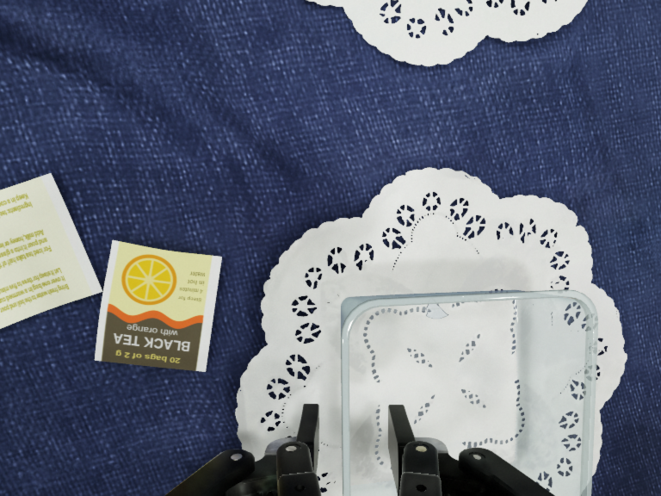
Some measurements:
By my estimate, the white doily near (442,52) is 0.25 metres from the camera.
The distance between the lens and the spot at pixel (610,344) is 0.29 metres.
Taking depth into account, the clear plastic container near (543,408) and the white doily near (442,52) are 0.21 metres apart.
The spot at pixel (579,41) and the pale yellow packet near (36,238) sit about 0.33 metres from each other.
The distance of the spot at pixel (185,433) from the spot at pixel (610,344) is about 0.27 metres.
The vector from the spot at pixel (116,114) to the spot at pixel (46,316) has a length of 0.11 metres.
The distance from the camera to the spot at pixel (116,114) is 0.23 metres.
